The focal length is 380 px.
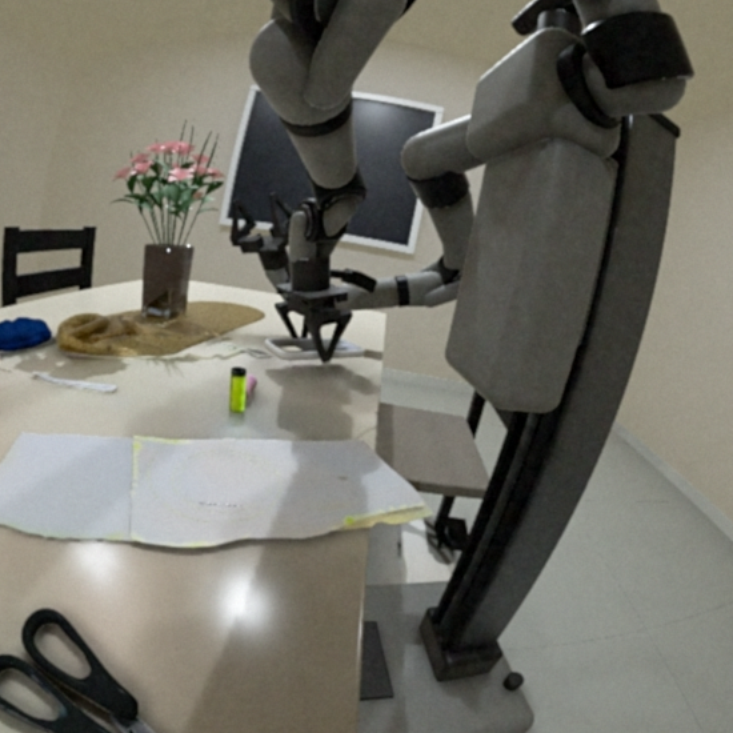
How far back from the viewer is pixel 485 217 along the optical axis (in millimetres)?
401

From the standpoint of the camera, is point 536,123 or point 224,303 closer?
point 536,123

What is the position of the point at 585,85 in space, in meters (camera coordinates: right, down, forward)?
(0.189, -0.252, 0.226)

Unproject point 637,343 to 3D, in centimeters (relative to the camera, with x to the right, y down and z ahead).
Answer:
(34.5, -2.9, 39.1)

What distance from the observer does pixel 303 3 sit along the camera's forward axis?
5.08 inches

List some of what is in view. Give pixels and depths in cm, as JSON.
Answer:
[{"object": "white rectangular sheet", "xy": [225, 481], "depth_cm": 27.2}, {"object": "black handled scissors", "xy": [60, 619], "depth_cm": 11.4}, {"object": "golden brown cloth", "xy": [92, 329], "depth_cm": 49.9}, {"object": "dark brown vase", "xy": [157, 267], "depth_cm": 65.7}, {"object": "blue cloth", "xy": [25, 337], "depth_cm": 40.4}, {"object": "pink flowers", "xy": [181, 171], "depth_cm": 58.0}]

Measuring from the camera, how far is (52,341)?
46.0 centimetres

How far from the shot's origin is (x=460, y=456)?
3.206ft

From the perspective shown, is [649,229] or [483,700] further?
[483,700]

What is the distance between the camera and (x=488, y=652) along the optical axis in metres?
0.560

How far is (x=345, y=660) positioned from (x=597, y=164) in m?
0.442

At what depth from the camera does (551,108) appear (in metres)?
0.251

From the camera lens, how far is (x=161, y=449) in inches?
11.40

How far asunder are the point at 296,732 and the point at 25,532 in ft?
0.668

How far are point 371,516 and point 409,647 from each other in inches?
24.52

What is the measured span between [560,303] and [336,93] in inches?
10.53

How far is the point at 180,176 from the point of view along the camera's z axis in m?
0.572

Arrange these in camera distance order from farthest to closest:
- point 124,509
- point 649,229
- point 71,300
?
point 71,300 > point 649,229 > point 124,509
